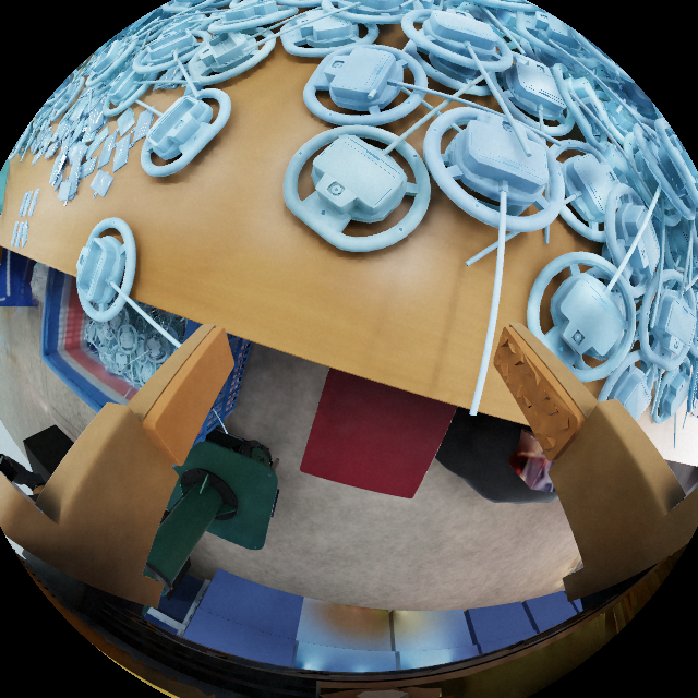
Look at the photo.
the blue plastic wheel at pixel (576, 302) L/R of the gripper: right
depth reading for the surface at (384, 125): 16.4 cm
end effector lateral offset to the blue wheel housing at pixel (104, 267): left by 22.8 cm
the blue plastic wheel at pixel (576, 302) approach depth from the fingertips: 8.7 cm
the surface at (384, 125) lateral side vs the fingertips: right
closest to fingertips between the surface at (310, 329) and the surface at (538, 166): the surface at (310, 329)
